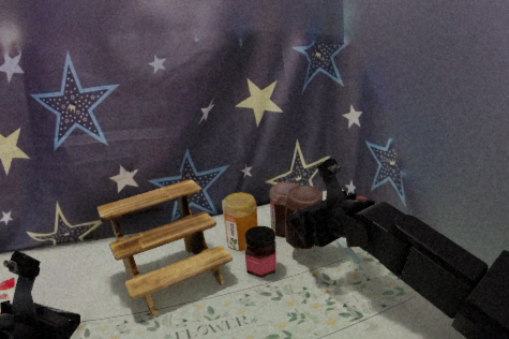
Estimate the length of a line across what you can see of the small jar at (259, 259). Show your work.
Physical span ~ 5.8 cm
Edge pixels: (245, 259), (276, 259)
Apparent span = 276 - 245 = 31 px
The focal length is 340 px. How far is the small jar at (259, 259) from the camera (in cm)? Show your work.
Depth = focal length * physical span / apparent span = 340 * 5.8 / 31 = 63.6 cm
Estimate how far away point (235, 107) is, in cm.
78.9
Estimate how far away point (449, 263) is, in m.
0.364
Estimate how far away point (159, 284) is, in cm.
53.7
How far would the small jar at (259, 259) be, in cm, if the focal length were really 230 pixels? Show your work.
Depth = focal length * physical span / apparent span = 230 * 5.8 / 31 = 43.0 cm
